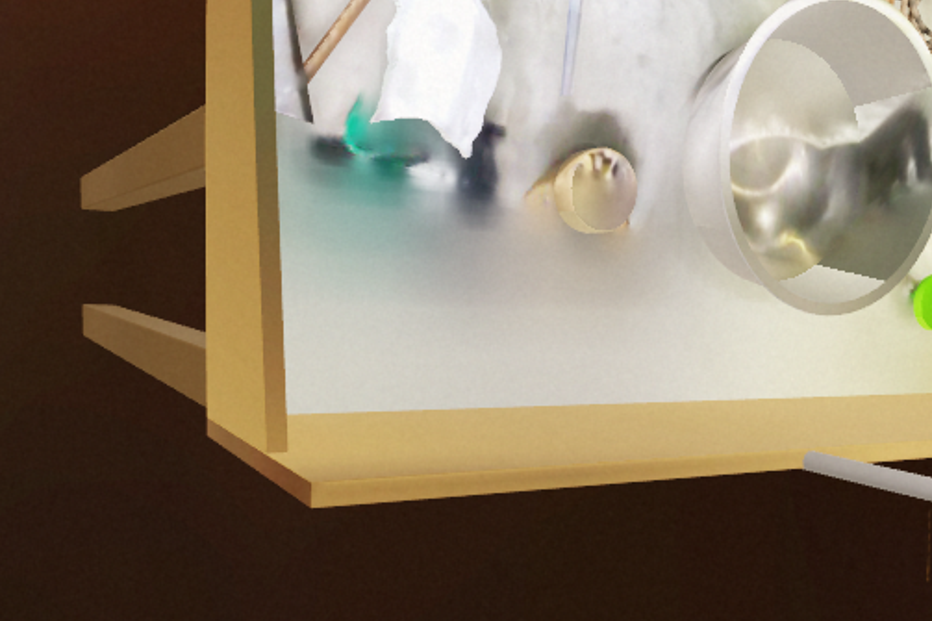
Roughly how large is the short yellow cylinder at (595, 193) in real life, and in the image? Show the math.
Real span ≈ 5.9 cm
Edge pixels: (595, 148), (595, 233)
Span in pixels = 233 - 148 = 85 px
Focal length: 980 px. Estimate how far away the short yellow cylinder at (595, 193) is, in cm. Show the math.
Distance from the camera = focal length * real span / span in pixels = 980 * 5.9 / 85 = 68.0 cm
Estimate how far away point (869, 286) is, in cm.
76.3
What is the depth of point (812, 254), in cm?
81.6
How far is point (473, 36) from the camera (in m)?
0.64
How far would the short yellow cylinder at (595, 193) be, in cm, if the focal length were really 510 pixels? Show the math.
Distance from the camera = focal length * real span / span in pixels = 510 * 5.9 / 85 = 35.4 cm
